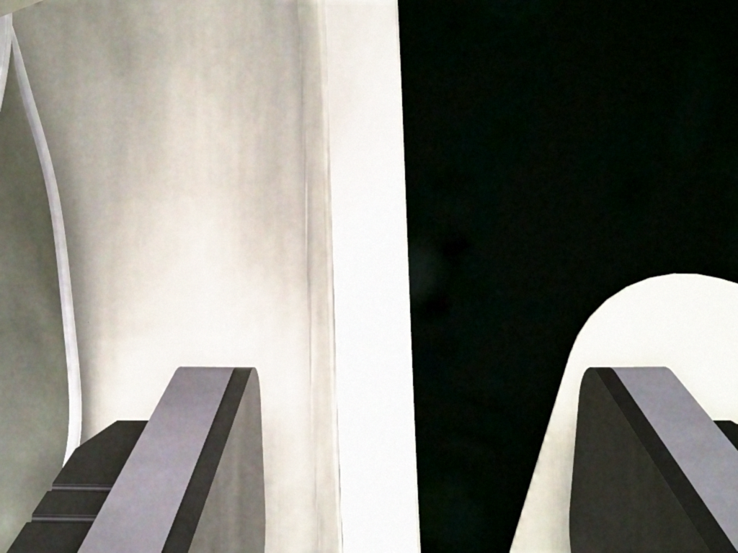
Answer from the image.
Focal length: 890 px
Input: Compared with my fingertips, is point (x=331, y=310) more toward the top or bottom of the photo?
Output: top
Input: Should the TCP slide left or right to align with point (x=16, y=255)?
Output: left
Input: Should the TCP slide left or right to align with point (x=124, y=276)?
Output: left
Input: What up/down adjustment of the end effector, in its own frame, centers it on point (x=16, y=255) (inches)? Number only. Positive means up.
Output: 0.5
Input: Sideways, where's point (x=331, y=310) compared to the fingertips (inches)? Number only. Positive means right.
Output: -0.3
